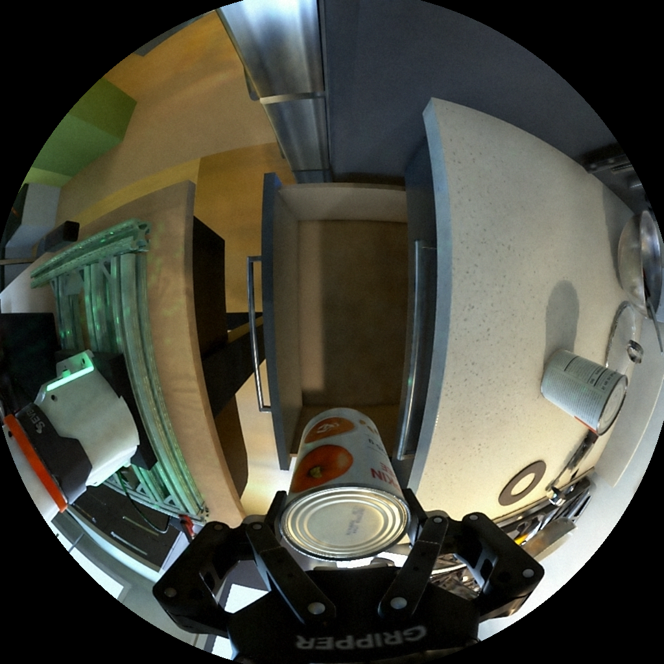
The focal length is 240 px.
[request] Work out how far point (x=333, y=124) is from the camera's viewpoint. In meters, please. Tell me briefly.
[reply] Maybe 0.236 m.
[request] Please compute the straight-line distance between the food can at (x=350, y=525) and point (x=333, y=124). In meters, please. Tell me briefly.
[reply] Best guess: 0.414 m.
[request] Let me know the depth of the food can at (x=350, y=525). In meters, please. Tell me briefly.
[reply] Depth: 0.103 m.
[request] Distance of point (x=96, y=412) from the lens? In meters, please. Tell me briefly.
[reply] Maybe 0.164 m.
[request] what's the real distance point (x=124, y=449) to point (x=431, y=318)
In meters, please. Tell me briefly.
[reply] Best guess: 0.451 m.
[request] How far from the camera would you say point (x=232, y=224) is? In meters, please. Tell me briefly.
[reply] Looks like 1.029 m.
